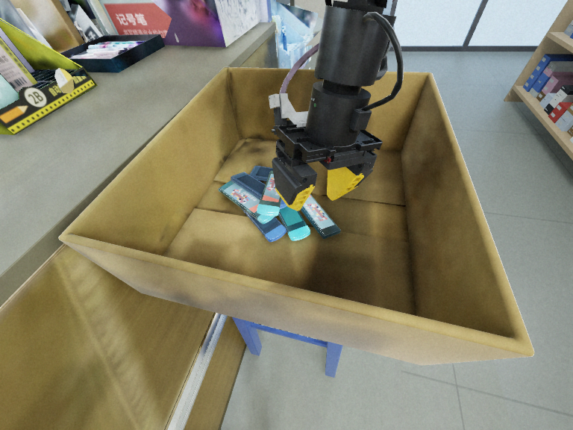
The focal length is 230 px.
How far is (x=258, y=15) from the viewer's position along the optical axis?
63.8 centimetres

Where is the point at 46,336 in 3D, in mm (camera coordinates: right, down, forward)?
(-221, 111, 213)

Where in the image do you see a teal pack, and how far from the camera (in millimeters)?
(312, 209), 352 millimeters

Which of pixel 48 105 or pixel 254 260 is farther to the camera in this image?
pixel 48 105

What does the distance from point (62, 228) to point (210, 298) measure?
0.150 meters

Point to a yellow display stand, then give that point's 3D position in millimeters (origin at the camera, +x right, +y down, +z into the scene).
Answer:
(63,72), at (-355, -227, 368)

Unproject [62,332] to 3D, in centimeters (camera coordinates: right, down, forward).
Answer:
(-21.8, 11.4, 22.6)

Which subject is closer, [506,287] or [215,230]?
[506,287]

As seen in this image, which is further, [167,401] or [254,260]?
[167,401]

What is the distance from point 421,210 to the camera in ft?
0.978

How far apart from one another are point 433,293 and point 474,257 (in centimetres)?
7.2

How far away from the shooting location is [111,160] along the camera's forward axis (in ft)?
0.879

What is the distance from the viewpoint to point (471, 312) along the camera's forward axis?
0.170 metres

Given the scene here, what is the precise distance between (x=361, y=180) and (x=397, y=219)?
100 millimetres

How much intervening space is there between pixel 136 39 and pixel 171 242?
0.554 m

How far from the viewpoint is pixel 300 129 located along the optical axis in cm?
25.8

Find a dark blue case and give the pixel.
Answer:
[245,181]

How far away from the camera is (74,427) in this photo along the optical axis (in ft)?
0.825

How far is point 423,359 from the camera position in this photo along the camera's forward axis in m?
0.206

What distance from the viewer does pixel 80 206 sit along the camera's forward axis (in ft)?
0.746
